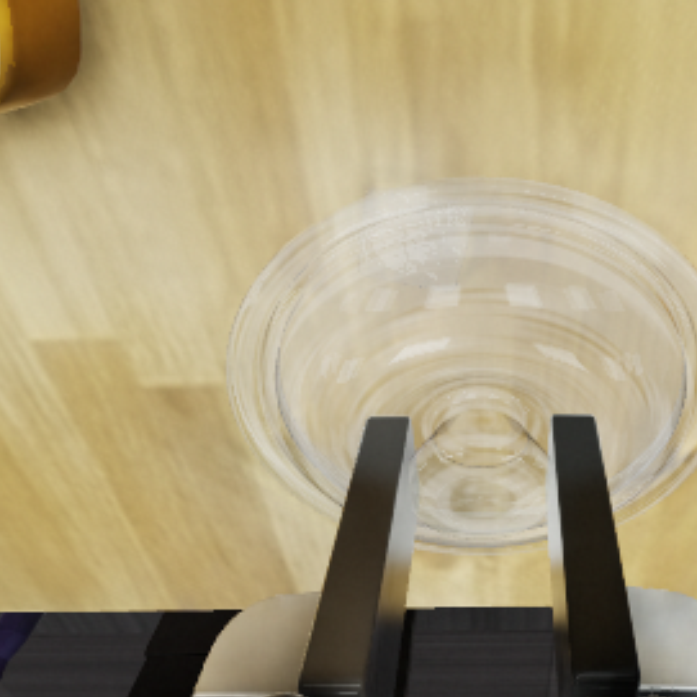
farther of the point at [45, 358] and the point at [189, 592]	the point at [189, 592]
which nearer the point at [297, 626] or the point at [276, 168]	the point at [297, 626]
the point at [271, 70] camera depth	11.6 centimeters
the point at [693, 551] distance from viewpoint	19.3 centimeters
